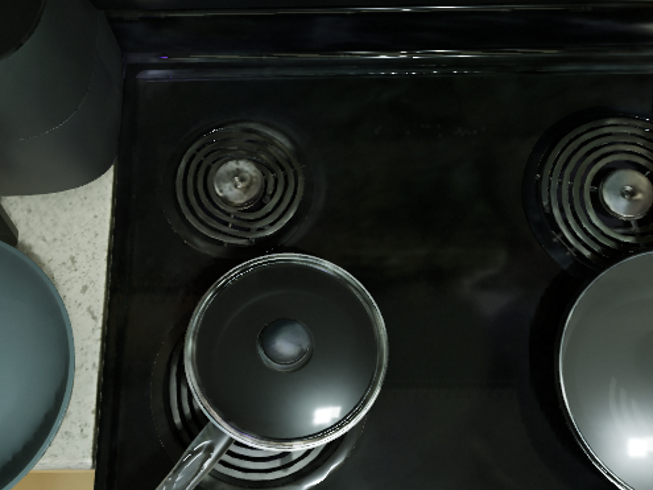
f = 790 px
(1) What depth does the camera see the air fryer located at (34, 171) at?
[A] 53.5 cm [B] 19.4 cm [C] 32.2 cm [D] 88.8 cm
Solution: D
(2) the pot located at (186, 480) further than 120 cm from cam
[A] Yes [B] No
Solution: B
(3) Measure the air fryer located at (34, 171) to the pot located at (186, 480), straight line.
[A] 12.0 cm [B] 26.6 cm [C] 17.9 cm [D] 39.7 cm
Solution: D
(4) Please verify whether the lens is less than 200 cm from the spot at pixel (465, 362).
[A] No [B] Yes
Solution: B
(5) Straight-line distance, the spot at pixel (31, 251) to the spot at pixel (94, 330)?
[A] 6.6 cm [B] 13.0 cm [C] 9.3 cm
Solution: B
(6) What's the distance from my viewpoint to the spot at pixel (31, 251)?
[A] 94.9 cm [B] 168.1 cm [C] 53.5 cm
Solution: A
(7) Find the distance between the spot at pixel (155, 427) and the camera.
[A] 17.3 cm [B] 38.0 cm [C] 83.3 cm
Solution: C
